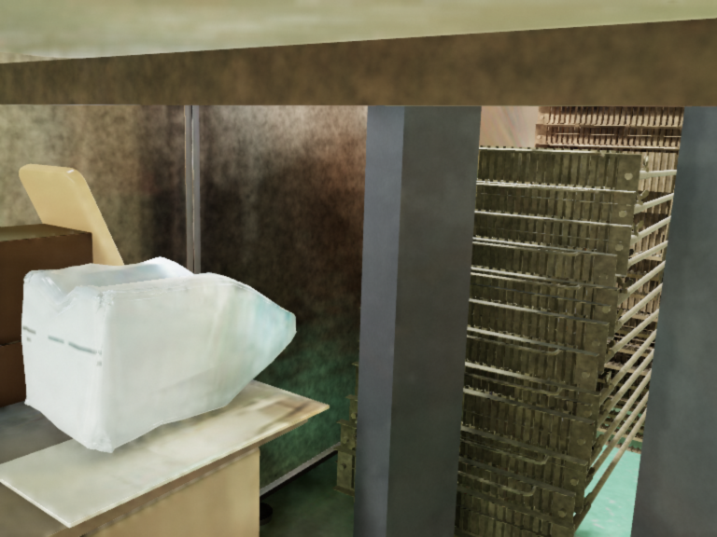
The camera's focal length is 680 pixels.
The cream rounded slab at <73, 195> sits 496 mm from the camera.
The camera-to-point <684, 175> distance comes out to 467 mm.
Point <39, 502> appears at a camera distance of 347 mm.
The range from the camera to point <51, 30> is 368 mm.
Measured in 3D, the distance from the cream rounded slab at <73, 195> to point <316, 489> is 1105 mm.
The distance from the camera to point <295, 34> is 351 mm.
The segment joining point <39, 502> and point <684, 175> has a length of 447 mm.
